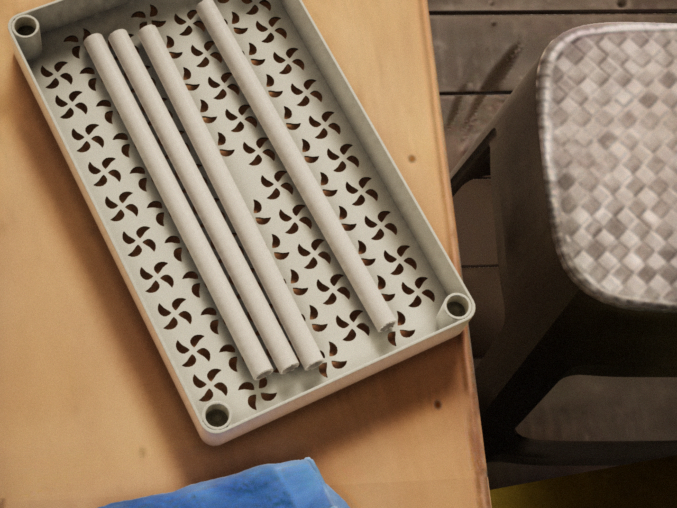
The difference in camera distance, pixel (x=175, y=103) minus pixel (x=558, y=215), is -0.306 meters.
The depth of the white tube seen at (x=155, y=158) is 0.814 meters.
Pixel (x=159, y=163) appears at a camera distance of 0.813 meters.
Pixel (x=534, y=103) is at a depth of 1.191 meters.
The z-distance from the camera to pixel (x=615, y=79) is 1.201 meters.
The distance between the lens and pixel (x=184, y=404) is 0.771 meters.
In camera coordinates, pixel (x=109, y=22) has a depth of 0.860 meters.
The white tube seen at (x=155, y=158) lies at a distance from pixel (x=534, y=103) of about 0.470 meters.
